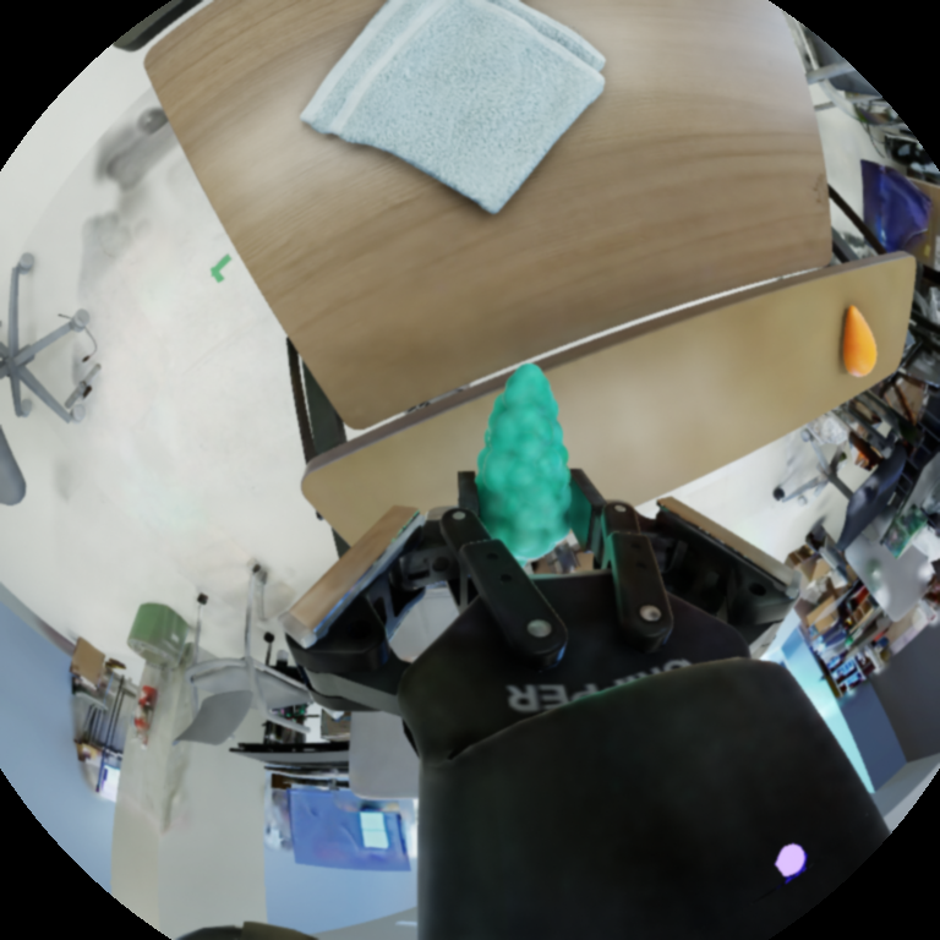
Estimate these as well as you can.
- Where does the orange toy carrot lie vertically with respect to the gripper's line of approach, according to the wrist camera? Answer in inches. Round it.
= up by 4
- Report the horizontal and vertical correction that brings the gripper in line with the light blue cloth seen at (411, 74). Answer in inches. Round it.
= left by 2; up by 10
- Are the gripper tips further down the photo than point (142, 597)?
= no
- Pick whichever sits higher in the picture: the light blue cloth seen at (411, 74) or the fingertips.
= the light blue cloth seen at (411, 74)
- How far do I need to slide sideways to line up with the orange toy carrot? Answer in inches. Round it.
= right by 12
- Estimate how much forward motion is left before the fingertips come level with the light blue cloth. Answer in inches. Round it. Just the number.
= 4
